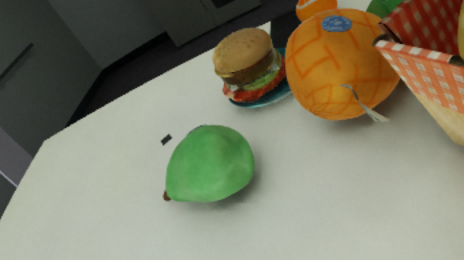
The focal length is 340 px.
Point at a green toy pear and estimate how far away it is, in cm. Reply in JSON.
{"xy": [211, 175], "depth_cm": 23.4}
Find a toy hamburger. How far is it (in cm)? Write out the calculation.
Position in the image: (247, 78)
Edge pixels: (228, 36), (264, 93)
Span in pixels = √((264 - 228)² + (93 - 36)²) = 67 px
Real span ≈ 7.1 cm
Depth = focal length × real span / span in pixels = 340 × 7.1 / 67 = 36.0 cm
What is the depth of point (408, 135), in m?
0.235
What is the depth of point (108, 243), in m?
0.306
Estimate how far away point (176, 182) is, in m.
0.263
